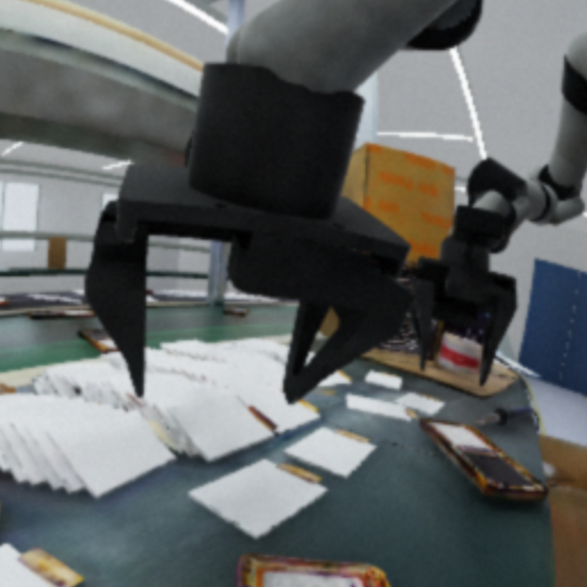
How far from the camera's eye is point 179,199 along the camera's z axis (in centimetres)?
11.9

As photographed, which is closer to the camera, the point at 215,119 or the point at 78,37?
the point at 215,119

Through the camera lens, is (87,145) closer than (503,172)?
No

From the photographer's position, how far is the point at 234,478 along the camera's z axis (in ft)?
0.590

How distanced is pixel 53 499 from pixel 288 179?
0.156m

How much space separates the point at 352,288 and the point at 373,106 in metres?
0.863

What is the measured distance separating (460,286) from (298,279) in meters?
0.277

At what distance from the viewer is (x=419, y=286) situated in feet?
1.232

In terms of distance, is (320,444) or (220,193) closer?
(220,193)

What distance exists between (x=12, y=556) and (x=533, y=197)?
63.3 centimetres

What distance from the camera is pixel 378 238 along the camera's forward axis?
139 mm

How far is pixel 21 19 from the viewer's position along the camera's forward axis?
263 mm

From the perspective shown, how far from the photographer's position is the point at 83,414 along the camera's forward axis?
18.2 centimetres

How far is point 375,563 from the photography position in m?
0.136

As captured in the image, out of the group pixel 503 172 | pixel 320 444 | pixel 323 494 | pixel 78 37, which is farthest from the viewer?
pixel 503 172

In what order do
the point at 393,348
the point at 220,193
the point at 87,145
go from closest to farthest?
the point at 220,193 < the point at 393,348 < the point at 87,145

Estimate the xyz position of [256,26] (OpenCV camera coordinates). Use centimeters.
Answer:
(-0.5, -8.2, 10.7)

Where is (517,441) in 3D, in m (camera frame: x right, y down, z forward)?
(0.220, 0.119, 0.331)

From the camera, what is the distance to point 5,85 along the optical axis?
42.6 cm

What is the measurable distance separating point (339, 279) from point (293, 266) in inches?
0.75

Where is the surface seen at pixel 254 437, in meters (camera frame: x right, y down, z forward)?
(-0.021, 0.083, 0.225)

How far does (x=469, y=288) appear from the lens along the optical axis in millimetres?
365

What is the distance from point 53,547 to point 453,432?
290 millimetres
